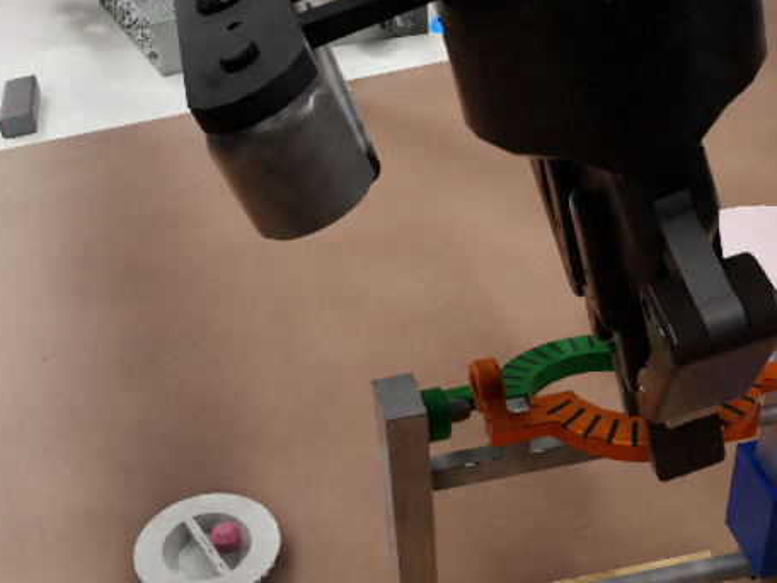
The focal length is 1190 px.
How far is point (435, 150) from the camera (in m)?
0.90
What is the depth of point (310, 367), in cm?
71.6
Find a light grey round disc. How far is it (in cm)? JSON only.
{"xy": [161, 554], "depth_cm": 59.5}
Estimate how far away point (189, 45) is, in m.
0.26
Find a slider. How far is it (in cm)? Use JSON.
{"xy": [759, 512], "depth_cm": 44.9}
